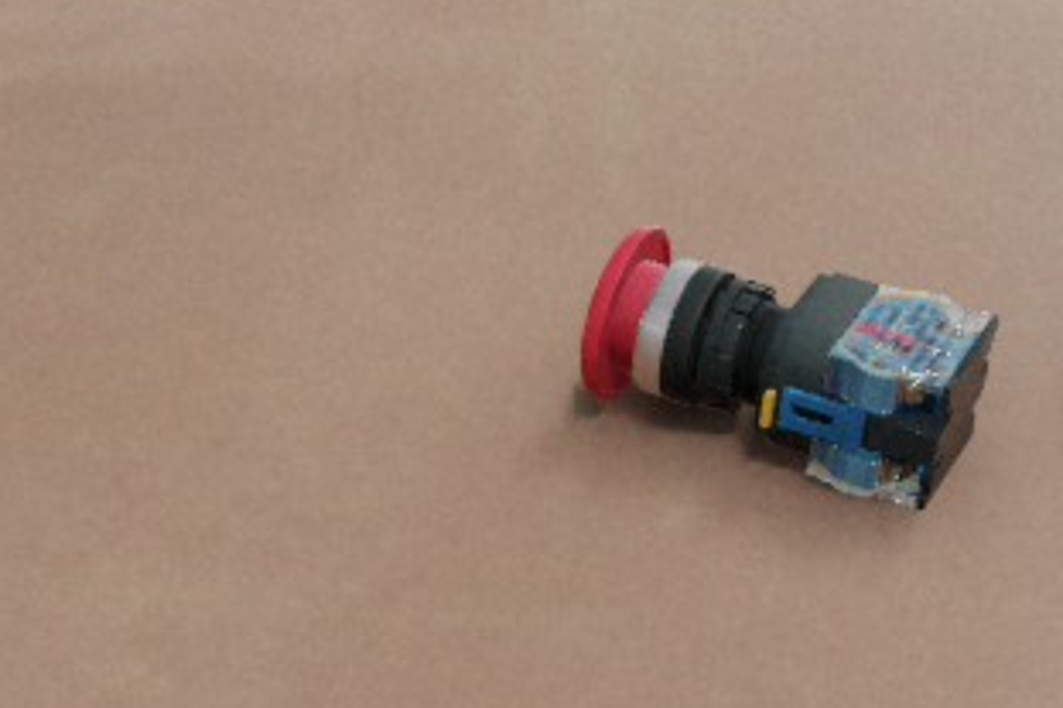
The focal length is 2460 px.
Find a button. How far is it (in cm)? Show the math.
Location: (859, 371)
Edges: (588, 317), (973, 414)
Apparent span = sqrt((973 - 588)^2 + (414 - 317)^2) = 397 px
Physical span: about 8.1 cm
Depth = focal length * physical span / apparent span = 2460 * 8.1 / 397 = 50.2 cm
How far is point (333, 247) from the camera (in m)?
0.601
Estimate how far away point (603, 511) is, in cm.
50.3
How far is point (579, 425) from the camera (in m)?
0.530
